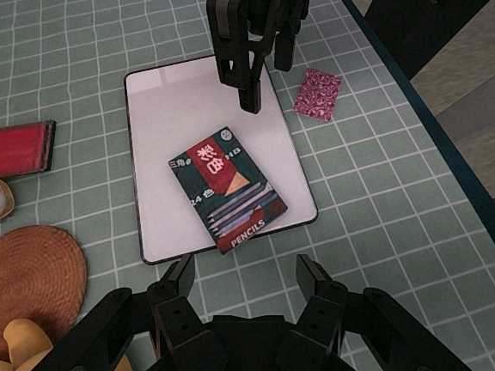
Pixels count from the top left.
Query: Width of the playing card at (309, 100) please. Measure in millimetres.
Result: About 56 millimeters.
